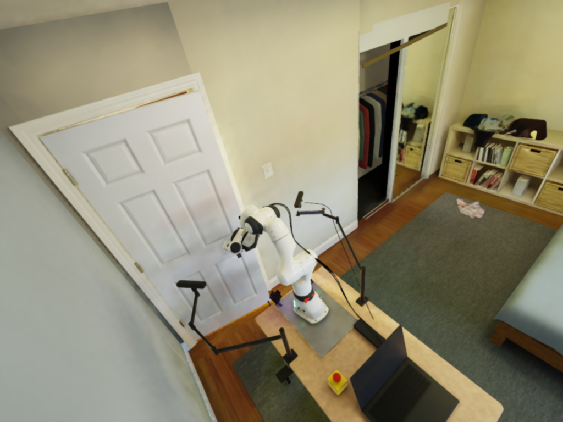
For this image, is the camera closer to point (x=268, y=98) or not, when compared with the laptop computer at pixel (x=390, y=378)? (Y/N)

N.

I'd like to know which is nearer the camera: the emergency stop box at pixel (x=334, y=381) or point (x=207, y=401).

The emergency stop box at pixel (x=334, y=381) is closest.

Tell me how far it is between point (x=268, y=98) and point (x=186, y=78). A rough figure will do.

Straight line: 0.6m.

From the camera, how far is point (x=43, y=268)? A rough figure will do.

Point (x=43, y=268) sits about 0.8m away.

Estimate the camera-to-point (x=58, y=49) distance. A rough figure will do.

Roughly 1.1m from the viewpoint.

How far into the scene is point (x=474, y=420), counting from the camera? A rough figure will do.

That's 1.1m.

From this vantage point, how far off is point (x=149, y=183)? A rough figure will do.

Estimated at 1.5m.

